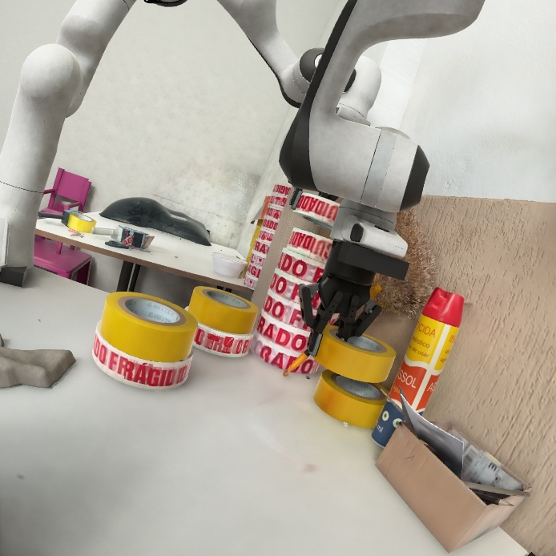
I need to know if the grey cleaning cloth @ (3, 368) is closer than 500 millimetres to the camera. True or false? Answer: True
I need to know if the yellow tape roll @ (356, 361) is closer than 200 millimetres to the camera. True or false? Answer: False
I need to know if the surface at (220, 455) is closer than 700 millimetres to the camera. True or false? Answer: True
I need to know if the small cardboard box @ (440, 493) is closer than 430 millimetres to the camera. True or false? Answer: True
